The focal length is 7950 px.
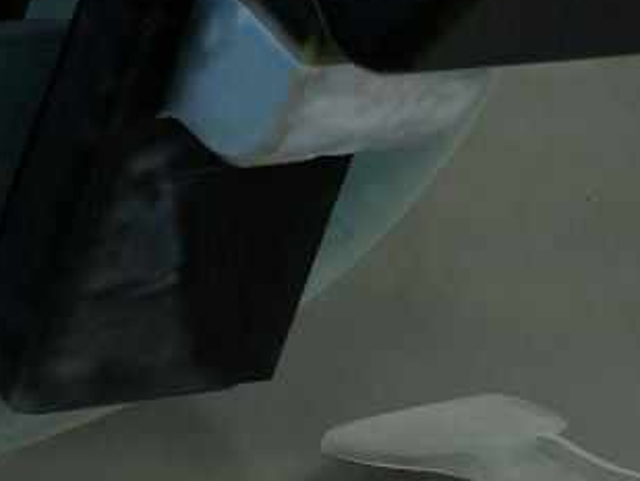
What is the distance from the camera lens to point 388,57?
476 mm

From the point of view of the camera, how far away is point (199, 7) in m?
0.50

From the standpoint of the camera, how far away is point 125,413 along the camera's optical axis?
635 millimetres

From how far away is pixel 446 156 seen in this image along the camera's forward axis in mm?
579

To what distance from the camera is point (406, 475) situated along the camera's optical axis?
2.018 ft

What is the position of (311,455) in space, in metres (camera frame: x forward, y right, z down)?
(0.622, -0.001, 0.017)

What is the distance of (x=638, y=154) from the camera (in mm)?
666

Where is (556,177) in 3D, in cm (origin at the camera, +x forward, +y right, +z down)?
(66.7, 2.0, -0.5)

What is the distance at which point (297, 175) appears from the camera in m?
0.52

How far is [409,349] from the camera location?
0.65 m

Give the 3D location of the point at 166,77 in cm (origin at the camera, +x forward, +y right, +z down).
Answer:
(50.5, -1.0, -1.0)

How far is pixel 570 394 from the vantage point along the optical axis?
63.1 centimetres
